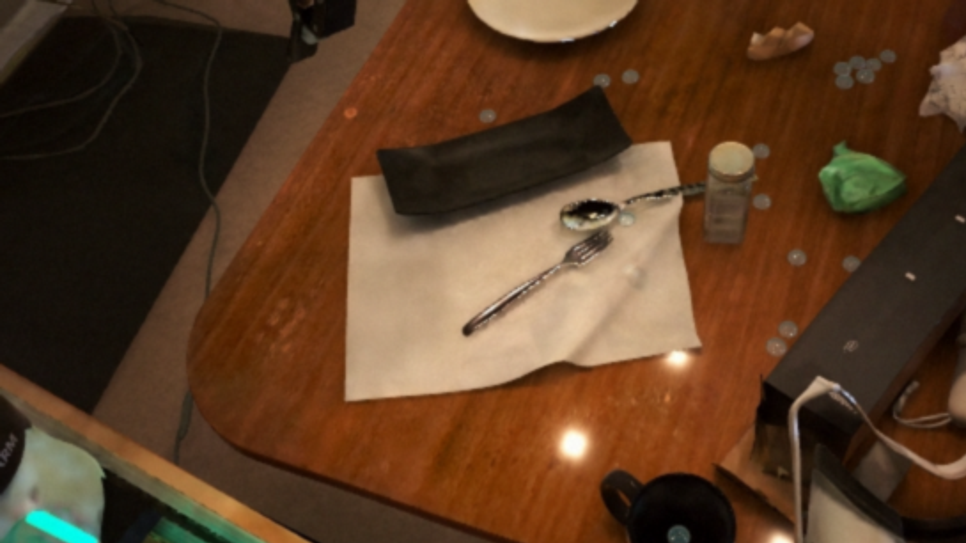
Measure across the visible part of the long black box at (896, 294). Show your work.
Actual size ≈ 10.3 cm
Opposite edges: (859, 264), (944, 333)
Size in the image = √((944 − 859)² + (333 − 264)²) = 109 px
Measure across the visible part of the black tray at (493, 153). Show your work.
Actual size ≈ 25.8 cm
Opposite edges: (388, 189), (619, 120)
Size in the image = √((619 − 388)² + (189 − 120)²) = 241 px
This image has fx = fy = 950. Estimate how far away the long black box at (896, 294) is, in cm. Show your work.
Distance = focal length × actual size ÷ size in the image = 950 × 10.3 ÷ 109 = 89.8 cm
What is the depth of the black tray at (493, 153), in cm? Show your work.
Distance = focal length × actual size ÷ size in the image = 950 × 25.8 ÷ 241 = 101.7 cm
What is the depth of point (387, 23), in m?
2.422
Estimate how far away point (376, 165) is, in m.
1.055
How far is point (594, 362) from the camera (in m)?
0.897
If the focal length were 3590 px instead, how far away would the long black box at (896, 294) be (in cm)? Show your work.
Distance = focal length × actual size ÷ size in the image = 3590 × 10.3 ÷ 109 = 339.2 cm
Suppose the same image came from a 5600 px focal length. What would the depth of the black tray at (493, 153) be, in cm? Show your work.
Distance = focal length × actual size ÷ size in the image = 5600 × 25.8 ÷ 241 = 599.5 cm
